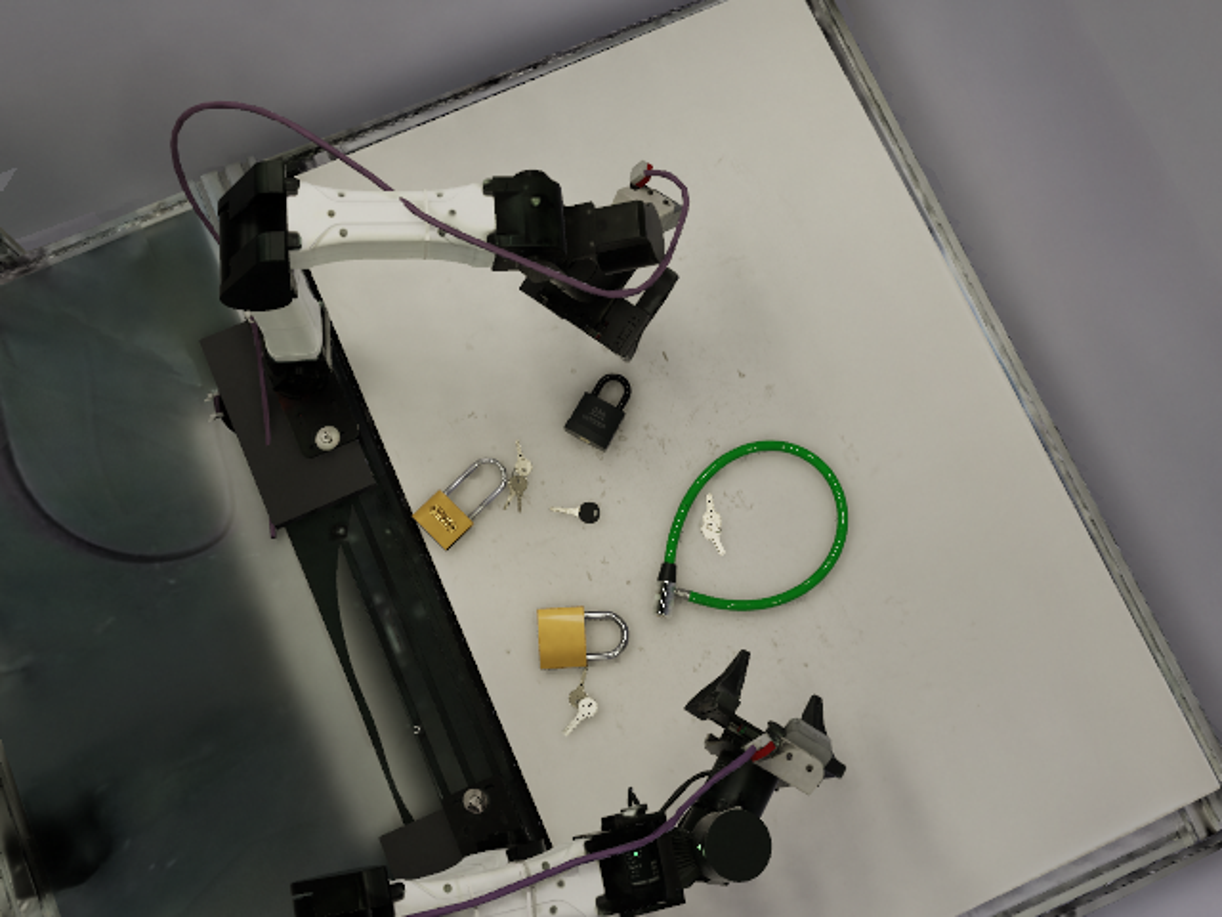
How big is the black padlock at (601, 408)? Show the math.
Physical span: about 9.2 cm
Endpoints: (584, 440), (620, 374)
Span in the image = sqrt((620 - 584)^2 + (440 - 374)^2) = 75 px
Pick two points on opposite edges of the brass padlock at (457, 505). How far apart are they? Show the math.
Physical span: about 11.8 cm
Endpoints: (427, 533), (502, 464)
Span in the image = sqrt((502 - 427)^2 + (533 - 464)^2) = 102 px
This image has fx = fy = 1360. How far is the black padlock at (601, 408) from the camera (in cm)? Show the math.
Distance = focal length * physical span / span in the image = 1360 * 9.2 / 75 = 166.8 cm
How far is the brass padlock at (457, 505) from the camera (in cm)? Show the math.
Distance = focal length * physical span / span in the image = 1360 * 11.8 / 102 = 157.3 cm
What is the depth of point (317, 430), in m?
1.58
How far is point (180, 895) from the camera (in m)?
1.48
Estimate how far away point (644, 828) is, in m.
1.17
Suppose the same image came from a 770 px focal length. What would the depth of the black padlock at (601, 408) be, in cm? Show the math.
Distance = focal length * physical span / span in the image = 770 * 9.2 / 75 = 94.5 cm
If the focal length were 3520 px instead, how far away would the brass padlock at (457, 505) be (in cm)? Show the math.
Distance = focal length * physical span / span in the image = 3520 * 11.8 / 102 = 407.2 cm
